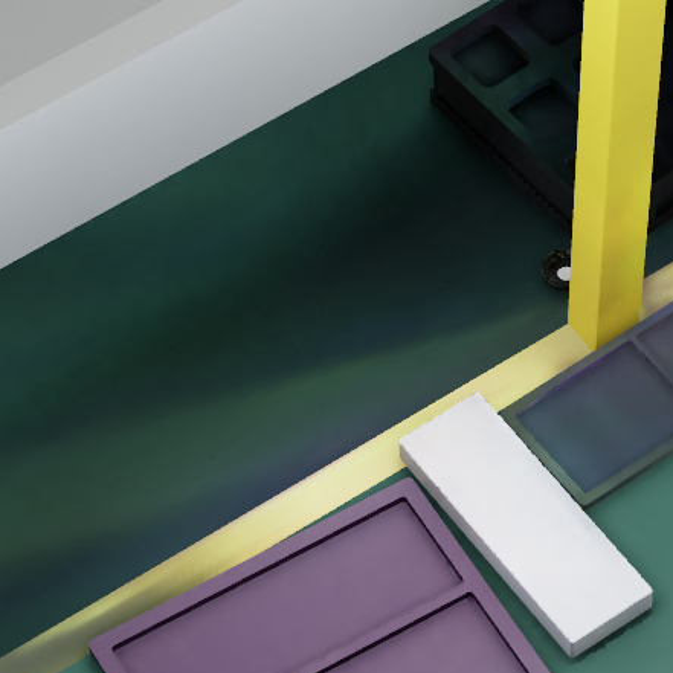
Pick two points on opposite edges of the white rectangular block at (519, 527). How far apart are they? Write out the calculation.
Actual span ~ 8.6 cm
Opposite edges: (485, 557), (564, 489)
Span in the image = sqrt((564 - 485)**2 + (557 - 489)**2) = 104 px
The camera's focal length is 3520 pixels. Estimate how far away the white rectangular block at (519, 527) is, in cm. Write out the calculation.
Distance = focal length * actual span / span in the image = 3520 * 8.6 / 104 = 291.1 cm
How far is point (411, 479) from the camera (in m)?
2.89
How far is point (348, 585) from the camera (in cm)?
284.6
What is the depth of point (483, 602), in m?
2.83
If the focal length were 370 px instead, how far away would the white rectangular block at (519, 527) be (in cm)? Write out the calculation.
Distance = focal length * actual span / span in the image = 370 * 8.6 / 104 = 30.6 cm
